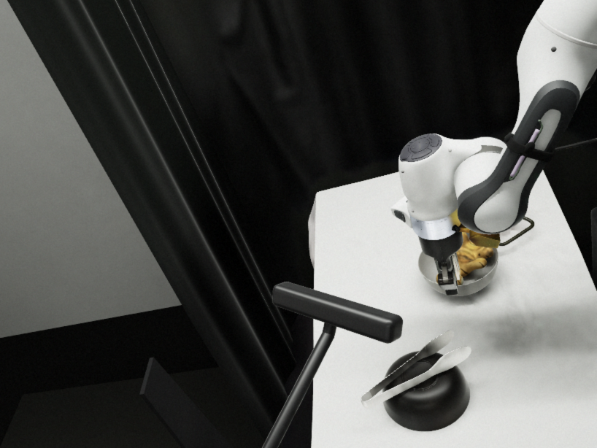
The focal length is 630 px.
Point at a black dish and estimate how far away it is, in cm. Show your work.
Position in the image: (445, 390)
Edges: (397, 423), (469, 385)
Size in pixels = √((469 − 397)² + (423 − 385)²) = 81 px
True size ≈ 15.5 cm
Distance = focal length × true size / size in pixels = 630 × 15.5 / 81 = 120.6 cm
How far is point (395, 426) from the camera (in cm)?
123.1
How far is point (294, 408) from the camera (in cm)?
73.2
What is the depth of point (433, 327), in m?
1.368
